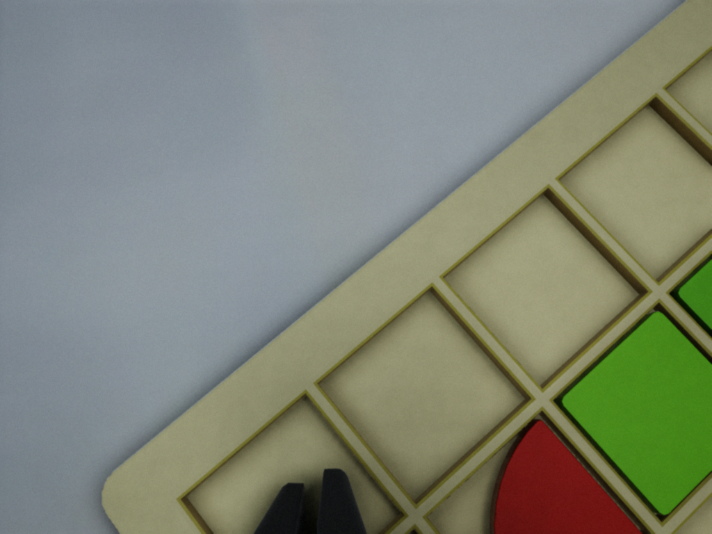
Q: How much lateral travel brings the tool tip in line with the surface at 323,386?
A: right 1 mm
Q: Along the line the hand is pointing, how far ahead of the fingertips does the surface at 487,395 lie?
A: 15 mm
Q: Sideways move to line up with the surface at 487,395, please.
A: right 30 mm
Q: Please give the three-axis offset from the jaws to the surface at 457,398.
A: right 25 mm / up 10 mm / forward 14 mm
Q: you need to point at the surface at 323,386 - up or down in your camera picture?
A: up
Q: How far must I push the gripper forward so the fingertips line up with the surface at 323,386?
A: 15 mm
